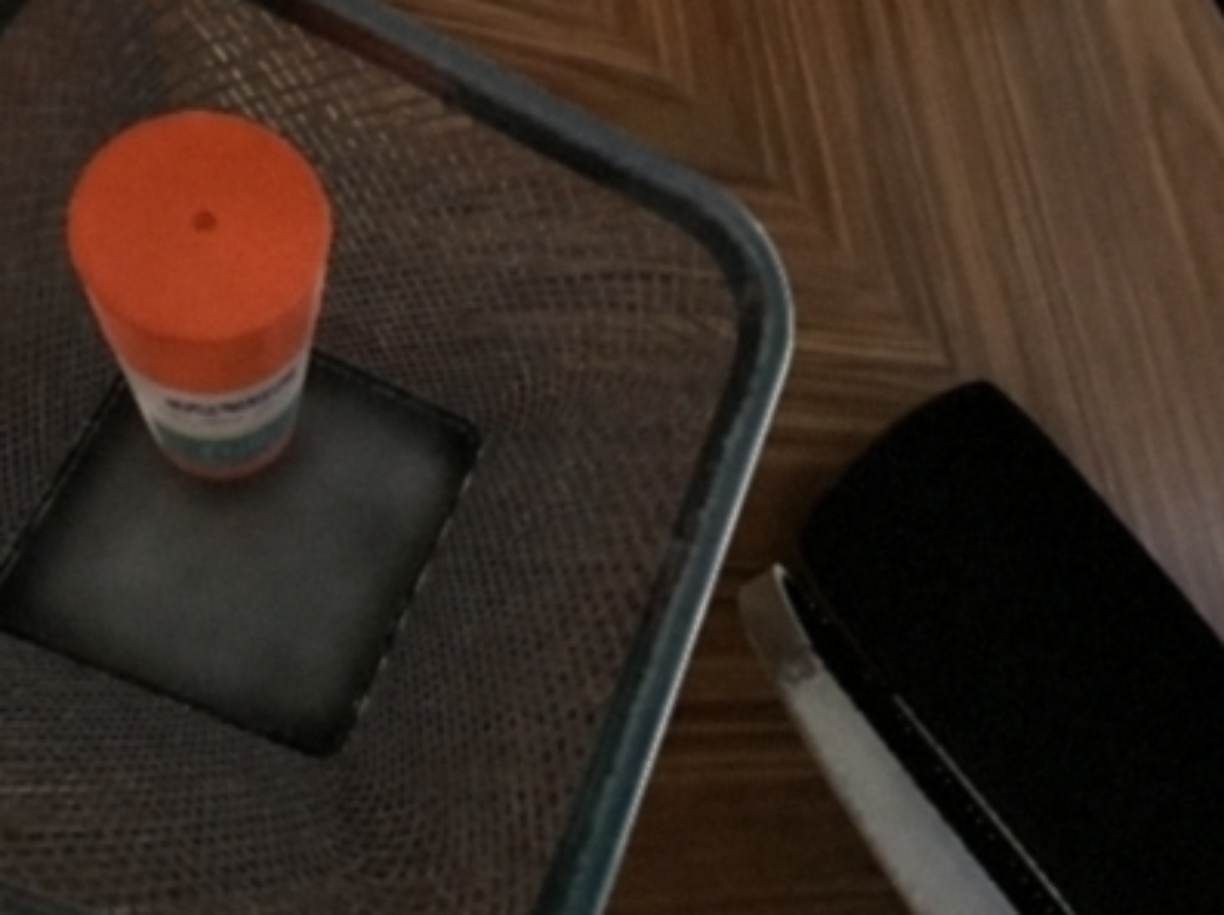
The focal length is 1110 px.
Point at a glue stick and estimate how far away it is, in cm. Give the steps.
Location: (195, 423)
Edges: (145, 421), (298, 404)
Apparent size = √((298 - 145)² + (421 - 404)²) = 154 px
Physical size ≈ 2.3 cm
Distance = focal length × physical size / apparent size = 1110 × 2.3 / 154 = 16.6 cm
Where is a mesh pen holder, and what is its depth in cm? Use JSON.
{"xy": [328, 605], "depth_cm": 20.8}
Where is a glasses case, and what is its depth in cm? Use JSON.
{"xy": [1117, 824], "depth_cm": 24.3}
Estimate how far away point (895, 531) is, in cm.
24.3
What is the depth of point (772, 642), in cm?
17.3
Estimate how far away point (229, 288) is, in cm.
11.7
